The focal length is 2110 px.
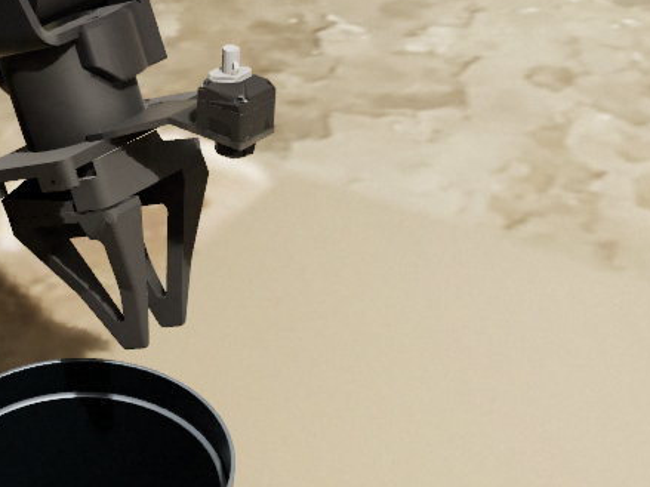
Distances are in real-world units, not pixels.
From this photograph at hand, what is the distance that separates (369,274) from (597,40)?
333 mm

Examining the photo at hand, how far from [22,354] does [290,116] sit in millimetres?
298

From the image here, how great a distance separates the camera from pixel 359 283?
1.259 m

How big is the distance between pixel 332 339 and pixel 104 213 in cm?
31.8

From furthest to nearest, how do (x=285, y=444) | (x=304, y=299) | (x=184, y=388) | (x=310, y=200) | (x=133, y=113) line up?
(x=310, y=200)
(x=304, y=299)
(x=285, y=444)
(x=184, y=388)
(x=133, y=113)

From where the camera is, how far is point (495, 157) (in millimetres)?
1376

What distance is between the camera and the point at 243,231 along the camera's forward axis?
129.4 cm

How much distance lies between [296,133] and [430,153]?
0.290ft

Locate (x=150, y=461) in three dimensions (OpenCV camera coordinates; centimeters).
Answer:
(-8.6, 10.8, 104.2)

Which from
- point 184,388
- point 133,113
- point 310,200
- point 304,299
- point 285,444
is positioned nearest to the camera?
point 133,113

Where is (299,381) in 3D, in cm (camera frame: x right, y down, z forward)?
(-1.4, 7.7, 118.3)

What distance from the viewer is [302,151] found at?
1369 mm

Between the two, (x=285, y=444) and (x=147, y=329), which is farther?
(x=285, y=444)

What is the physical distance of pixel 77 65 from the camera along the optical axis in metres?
0.924

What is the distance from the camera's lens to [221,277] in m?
1.256

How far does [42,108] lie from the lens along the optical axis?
0.930m

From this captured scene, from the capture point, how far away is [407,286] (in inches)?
49.58

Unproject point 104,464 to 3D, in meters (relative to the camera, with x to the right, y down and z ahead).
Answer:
(-0.110, 0.110, 1.052)

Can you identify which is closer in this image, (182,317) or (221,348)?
(182,317)

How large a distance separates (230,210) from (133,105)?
1.219ft

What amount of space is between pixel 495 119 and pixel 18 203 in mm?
531

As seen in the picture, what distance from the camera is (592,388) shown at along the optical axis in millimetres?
1192

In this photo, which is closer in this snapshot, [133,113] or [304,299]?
[133,113]
